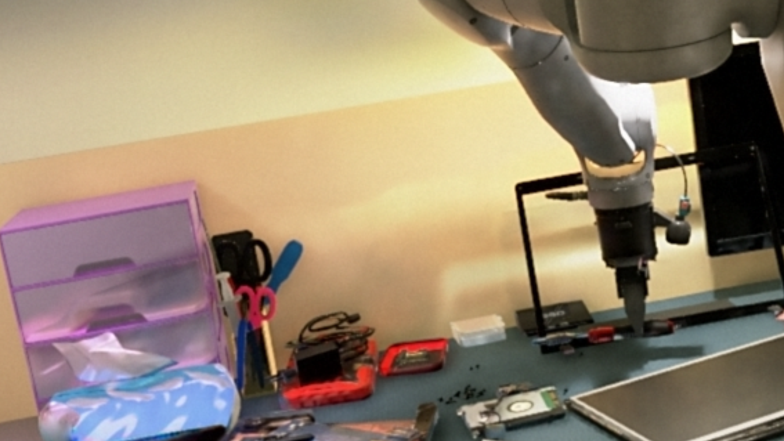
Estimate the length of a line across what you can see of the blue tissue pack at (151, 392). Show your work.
Actual span ≈ 21.7 cm
Endpoints: (38, 416), (230, 376)
Span in pixels = sqrt((230 - 38)^2 + (416 - 376)^2) = 196 px
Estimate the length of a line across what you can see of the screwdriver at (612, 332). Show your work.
Actual span ≈ 17.3 cm
Endpoints: (531, 343), (673, 325)
Span in pixels = sqrt((673 - 531)^2 + (343 - 325)^2) = 143 px
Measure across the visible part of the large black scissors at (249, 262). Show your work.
Actual span ≈ 7.8 cm
Endpoints: (221, 242), (269, 277)
Span in pixels = sqrt((269 - 221)^2 + (277 - 242)^2) = 59 px
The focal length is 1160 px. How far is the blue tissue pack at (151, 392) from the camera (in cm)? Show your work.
Depth = focal length * actual span / span in pixels = 1160 * 21.7 / 196 = 128.4 cm
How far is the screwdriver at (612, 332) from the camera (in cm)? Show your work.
Depth = focal length * actual span / span in pixels = 1160 * 17.3 / 143 = 140.3 cm
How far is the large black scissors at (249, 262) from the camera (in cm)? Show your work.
Depth = focal length * actual span / span in pixels = 1160 * 7.8 / 59 = 153.4 cm
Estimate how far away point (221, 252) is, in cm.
153.6
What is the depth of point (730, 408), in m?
1.20
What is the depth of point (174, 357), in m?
1.41
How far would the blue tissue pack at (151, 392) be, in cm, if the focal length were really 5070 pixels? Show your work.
Depth = focal length * actual span / span in pixels = 5070 * 21.7 / 196 = 561.3 cm
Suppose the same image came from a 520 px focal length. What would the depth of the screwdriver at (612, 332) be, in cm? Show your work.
Depth = focal length * actual span / span in pixels = 520 * 17.3 / 143 = 62.9 cm
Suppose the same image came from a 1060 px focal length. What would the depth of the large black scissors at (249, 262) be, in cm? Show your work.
Depth = focal length * actual span / span in pixels = 1060 * 7.8 / 59 = 140.1 cm
